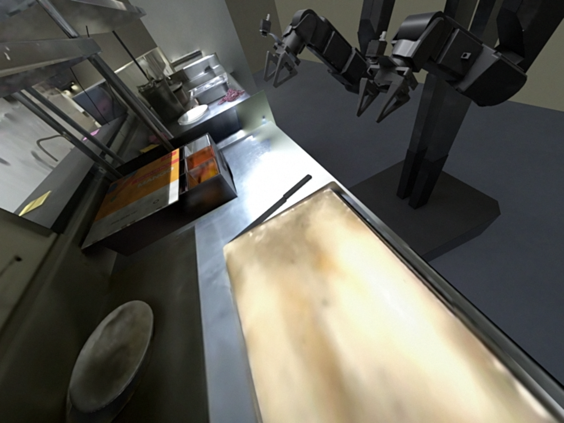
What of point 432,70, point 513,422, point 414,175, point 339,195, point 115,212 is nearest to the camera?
point 513,422

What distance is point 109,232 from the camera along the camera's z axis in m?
0.507

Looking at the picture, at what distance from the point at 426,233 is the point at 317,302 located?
0.989 meters

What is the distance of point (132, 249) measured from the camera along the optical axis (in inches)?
22.87

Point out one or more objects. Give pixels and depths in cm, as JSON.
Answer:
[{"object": "black knife", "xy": [284, 199], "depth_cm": 52.9}, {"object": "tall pot", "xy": [157, 92], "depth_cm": 126.9}, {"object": "small dish", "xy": [98, 386], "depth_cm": 36.5}, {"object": "black box", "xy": [128, 235], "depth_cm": 54.5}, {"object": "large white plate", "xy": [189, 114], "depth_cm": 130.9}]

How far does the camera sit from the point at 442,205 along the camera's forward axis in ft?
3.472

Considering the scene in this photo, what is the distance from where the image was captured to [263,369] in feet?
0.909

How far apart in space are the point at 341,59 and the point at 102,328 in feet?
3.357

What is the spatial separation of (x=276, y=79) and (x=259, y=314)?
0.637 metres

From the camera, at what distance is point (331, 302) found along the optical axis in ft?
0.997

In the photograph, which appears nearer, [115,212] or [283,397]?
[283,397]

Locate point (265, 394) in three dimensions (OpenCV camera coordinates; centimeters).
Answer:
(-2.3, 25.6, 26.0)

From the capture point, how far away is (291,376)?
0.863 feet

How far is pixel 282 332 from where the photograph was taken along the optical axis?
11.79 inches

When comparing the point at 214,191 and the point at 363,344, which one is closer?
the point at 363,344

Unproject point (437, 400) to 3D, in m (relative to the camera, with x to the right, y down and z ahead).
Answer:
(0.178, 0.216, 0.212)

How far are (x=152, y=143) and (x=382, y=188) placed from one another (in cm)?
151.0

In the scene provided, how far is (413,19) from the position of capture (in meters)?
0.377
